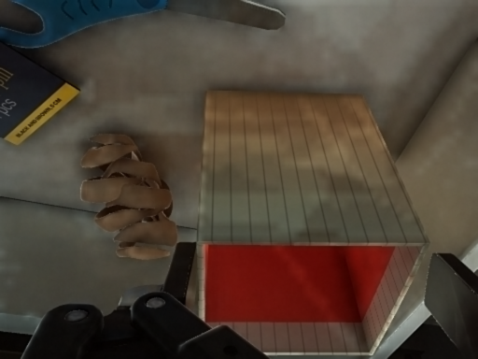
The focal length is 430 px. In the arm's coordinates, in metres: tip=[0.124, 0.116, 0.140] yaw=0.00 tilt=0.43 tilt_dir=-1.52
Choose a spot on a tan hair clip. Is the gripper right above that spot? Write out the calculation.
Tan hair clip: at (136, 199)
Spot straight below the gripper: (291, 155)
Error right in the image ≈ -0.072 m
Error up in the image ≈ -0.003 m
Image right, in the arm's axes = (cos(yaw), sin(yaw)) = (cos(0.00), sin(0.00)) = (1.000, 0.000)
Image up, in the arm's axes = (-sin(yaw), cos(yaw)) = (0.000, 1.000)
Move = error right * image right + error up * image up = -0.072 * (1.000, 0.000) + (-0.003) * (0.000, 1.000) = (-0.072, -0.003) m
Target = tip + move = (0.124, 0.116) + (-0.072, -0.003) = (0.052, 0.113) m
Length of the move = sqrt((-0.072)^2 + (-0.003)^2) = 0.072 m
Lined up (within 0.02 m)? 0.072 >= 0.02, so no
